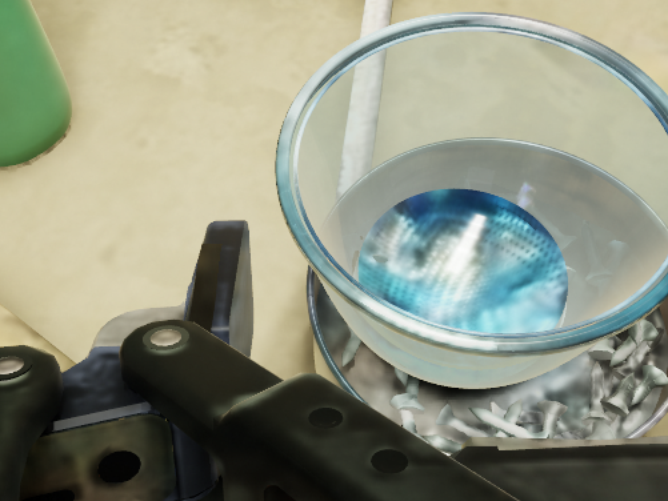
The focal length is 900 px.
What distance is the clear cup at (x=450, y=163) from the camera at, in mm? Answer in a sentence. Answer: The clear cup at (x=450, y=163) is at a depth of 215 millimeters.
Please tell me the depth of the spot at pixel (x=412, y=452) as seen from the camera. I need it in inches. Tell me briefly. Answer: The depth of the spot at pixel (x=412, y=452) is 3.3 inches.
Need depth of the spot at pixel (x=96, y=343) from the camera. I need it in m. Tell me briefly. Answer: The depth of the spot at pixel (x=96, y=343) is 0.121 meters.
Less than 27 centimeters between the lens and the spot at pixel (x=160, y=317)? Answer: yep
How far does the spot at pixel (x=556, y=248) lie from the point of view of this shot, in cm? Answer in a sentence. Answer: The spot at pixel (x=556, y=248) lies at roughly 20.8 centimeters from the camera.
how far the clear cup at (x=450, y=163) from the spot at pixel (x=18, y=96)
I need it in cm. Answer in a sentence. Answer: The real-world distance between the clear cup at (x=450, y=163) and the spot at pixel (x=18, y=96) is approximately 11.9 centimeters.
